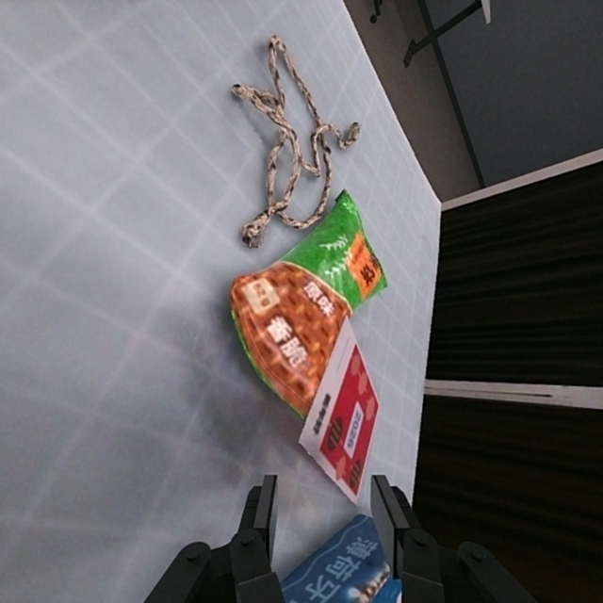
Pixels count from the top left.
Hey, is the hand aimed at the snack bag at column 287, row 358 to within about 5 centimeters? no
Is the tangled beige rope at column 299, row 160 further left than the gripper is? yes
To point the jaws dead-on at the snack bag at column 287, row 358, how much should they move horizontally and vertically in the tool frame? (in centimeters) 2.0 centimeters to the left, then 6.8 centimeters up
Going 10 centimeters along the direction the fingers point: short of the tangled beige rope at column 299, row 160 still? no
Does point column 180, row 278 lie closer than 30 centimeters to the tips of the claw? yes
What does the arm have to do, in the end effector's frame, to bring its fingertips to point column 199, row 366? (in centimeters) 7.0 centimeters to the left, then 6.4 centimeters up, then 1.7 centimeters forward
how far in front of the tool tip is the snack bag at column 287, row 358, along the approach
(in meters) 0.019 meters
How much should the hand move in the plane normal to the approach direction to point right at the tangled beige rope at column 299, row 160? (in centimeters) 1.4 centimeters to the left, then 19.9 centimeters up
